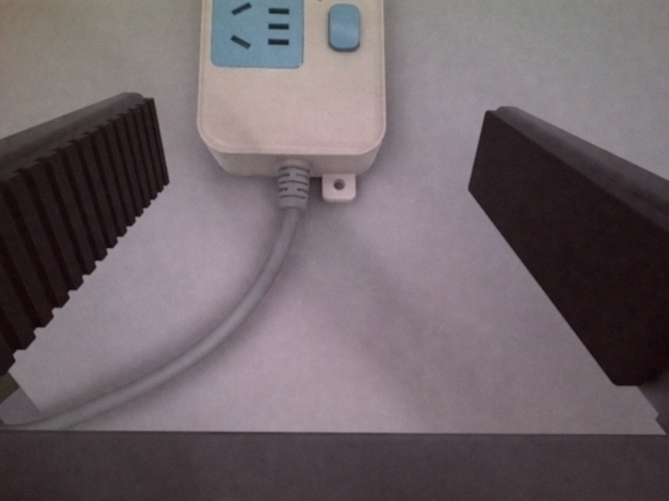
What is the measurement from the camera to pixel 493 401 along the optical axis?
0.542 ft

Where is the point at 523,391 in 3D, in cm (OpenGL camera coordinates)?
(7.8, -5.8, -16.6)

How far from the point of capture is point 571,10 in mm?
191

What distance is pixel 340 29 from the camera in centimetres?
14.9

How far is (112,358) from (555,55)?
23.5 centimetres

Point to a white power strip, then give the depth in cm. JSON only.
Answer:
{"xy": [256, 120], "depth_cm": 14.5}

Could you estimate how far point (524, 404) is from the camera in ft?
0.544

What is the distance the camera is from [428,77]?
0.600 feet

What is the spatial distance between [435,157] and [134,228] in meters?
0.132

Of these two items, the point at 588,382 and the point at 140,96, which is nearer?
the point at 140,96

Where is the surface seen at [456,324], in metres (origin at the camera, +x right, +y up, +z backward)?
(0.051, -0.031, -0.169)

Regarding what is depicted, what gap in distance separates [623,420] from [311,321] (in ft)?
0.445

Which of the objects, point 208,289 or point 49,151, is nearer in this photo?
point 49,151

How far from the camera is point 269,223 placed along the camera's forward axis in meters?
0.170

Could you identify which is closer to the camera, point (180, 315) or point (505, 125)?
point (505, 125)

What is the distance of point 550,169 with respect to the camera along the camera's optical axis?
66mm

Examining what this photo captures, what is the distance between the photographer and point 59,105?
0.172 m

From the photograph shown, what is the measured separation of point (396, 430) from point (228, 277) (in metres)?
0.092
